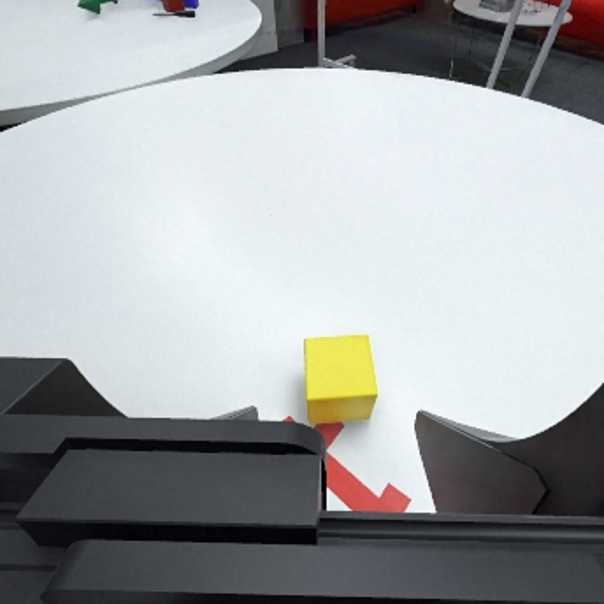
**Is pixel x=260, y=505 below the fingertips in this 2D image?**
Yes.

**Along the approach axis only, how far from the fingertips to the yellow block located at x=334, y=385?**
2.3 in or so.

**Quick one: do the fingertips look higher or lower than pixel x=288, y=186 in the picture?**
In the picture, the fingertips appear lower than pixel x=288, y=186.

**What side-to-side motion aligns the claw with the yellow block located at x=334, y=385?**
Looks like 0.1 in left.

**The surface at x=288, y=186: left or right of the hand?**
That's left.

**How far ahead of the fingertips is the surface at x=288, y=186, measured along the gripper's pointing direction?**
14.3 in.

